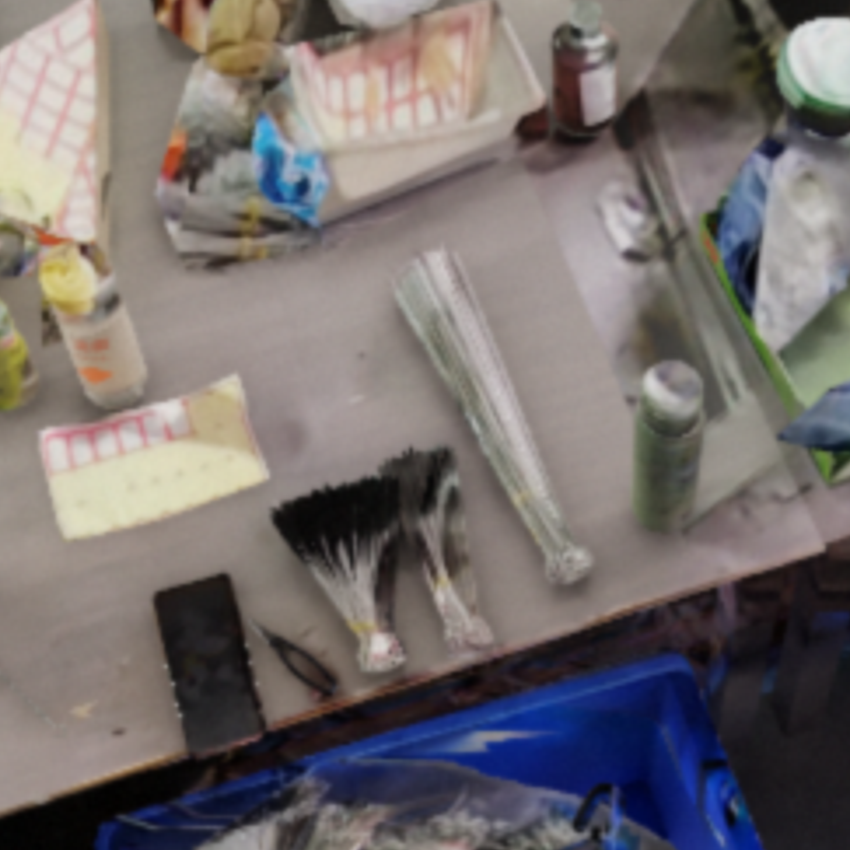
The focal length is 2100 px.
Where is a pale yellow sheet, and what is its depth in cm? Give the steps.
Position in the image: (173, 435)
Endpoints: (49, 489), (254, 431)
Apparent size = √((254 - 49)² + (489 - 431)²) = 213 px
Physical size ≈ 20.1 cm
Depth = focal length · physical size / apparent size = 2100 · 20.1 / 213 = 198.2 cm
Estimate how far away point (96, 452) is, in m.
1.998
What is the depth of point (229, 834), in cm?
189.5
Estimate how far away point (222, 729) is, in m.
1.846
